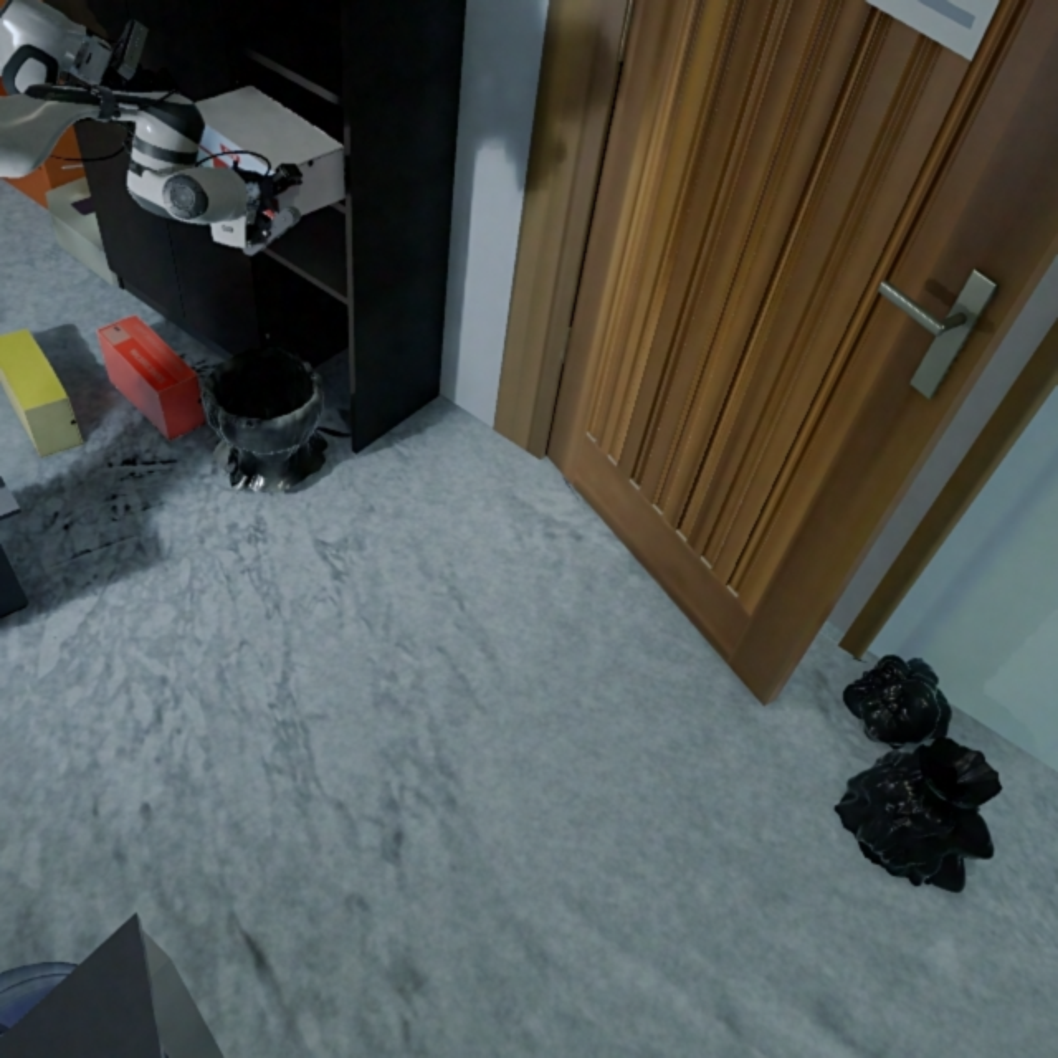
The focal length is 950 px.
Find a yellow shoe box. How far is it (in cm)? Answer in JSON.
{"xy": [38, 381], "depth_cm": 227.9}
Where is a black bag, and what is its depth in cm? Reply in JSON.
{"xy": [895, 827], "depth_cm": 184.7}
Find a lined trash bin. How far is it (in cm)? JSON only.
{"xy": [273, 427], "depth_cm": 217.2}
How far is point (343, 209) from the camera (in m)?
1.955
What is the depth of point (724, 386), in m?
1.846
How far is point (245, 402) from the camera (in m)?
2.387
